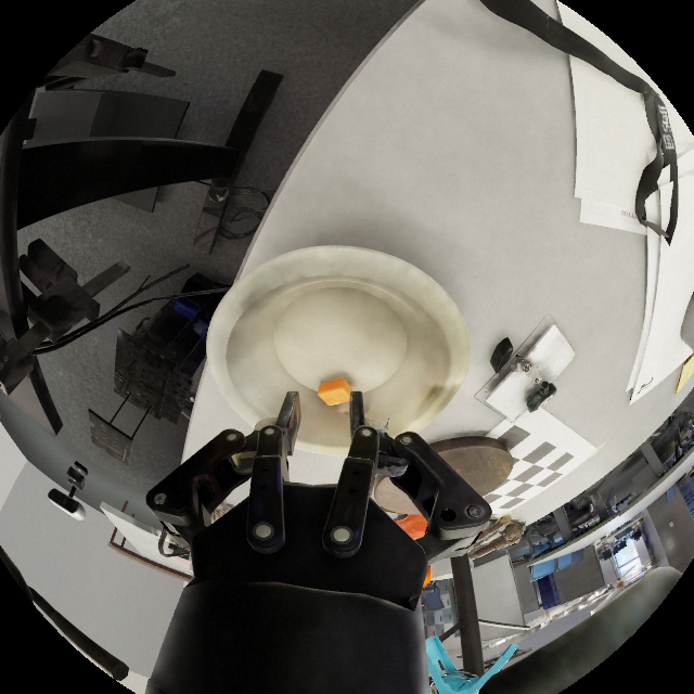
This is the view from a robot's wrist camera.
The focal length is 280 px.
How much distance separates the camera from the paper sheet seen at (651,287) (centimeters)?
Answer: 14.6 centimeters.
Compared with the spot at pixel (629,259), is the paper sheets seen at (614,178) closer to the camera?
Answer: Yes.
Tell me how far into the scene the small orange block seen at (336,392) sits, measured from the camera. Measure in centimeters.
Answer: 19.5 centimeters.
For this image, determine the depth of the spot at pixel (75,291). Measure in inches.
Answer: 6.9 inches.
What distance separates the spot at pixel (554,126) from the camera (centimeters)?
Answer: 9.8 centimeters.
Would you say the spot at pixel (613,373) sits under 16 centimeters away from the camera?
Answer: No.
